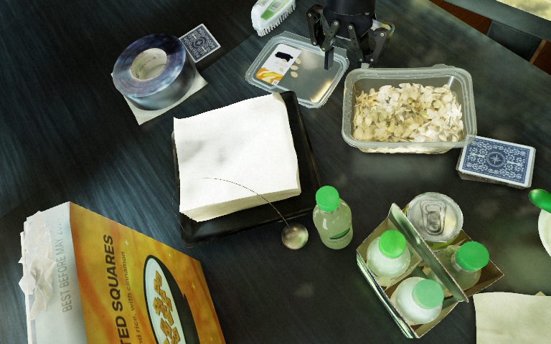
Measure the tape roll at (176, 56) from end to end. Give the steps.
Physical size ≈ 14.9 cm
Edges: (127, 99), (182, 44)
Size in pixels = √((182 − 127)² + (99 − 44)²) = 78 px
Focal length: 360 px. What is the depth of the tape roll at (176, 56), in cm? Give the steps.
Depth = focal length × physical size ÷ size in pixels = 360 × 14.9 ÷ 78 = 68.8 cm
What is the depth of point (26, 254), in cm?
28.8
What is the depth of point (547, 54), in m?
1.388
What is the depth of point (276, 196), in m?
0.522
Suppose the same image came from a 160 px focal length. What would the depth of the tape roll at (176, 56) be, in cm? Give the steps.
Depth = focal length × physical size ÷ size in pixels = 160 × 14.9 ÷ 78 = 30.6 cm
